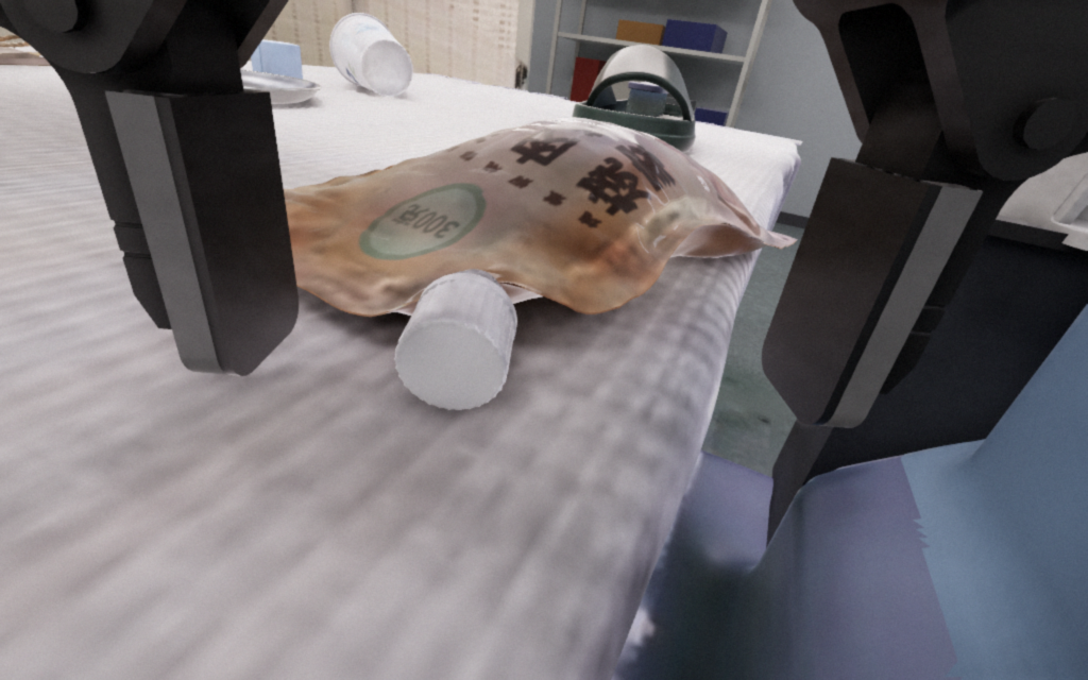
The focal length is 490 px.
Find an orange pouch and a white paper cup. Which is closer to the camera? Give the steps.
Orange pouch: at (572, 185), depth ≈ 13.0 cm
White paper cup: at (356, 52), depth ≈ 49.7 cm
Depths: 13.0 < 49.7
Closer: orange pouch
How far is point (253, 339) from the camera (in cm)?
7.4
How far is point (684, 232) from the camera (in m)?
0.14
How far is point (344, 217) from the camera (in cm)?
13.1
